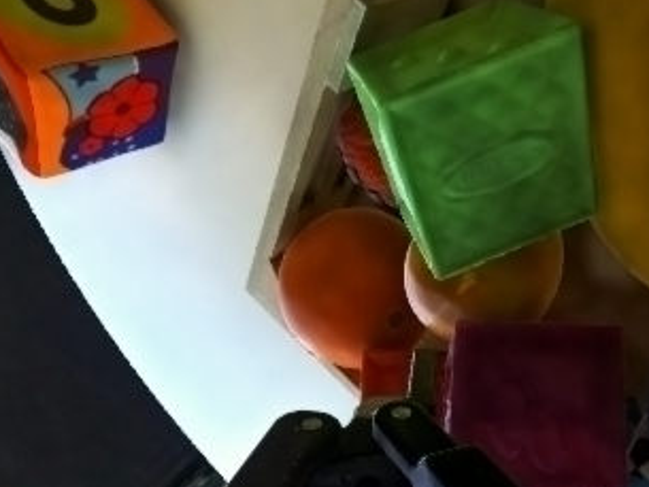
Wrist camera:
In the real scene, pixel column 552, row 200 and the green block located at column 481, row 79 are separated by 4.1 cm, point to point.
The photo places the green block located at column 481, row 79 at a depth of 14.2 cm.
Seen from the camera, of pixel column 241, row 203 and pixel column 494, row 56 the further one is pixel column 241, row 203.
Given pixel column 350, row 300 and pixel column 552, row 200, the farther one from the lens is pixel column 350, row 300.
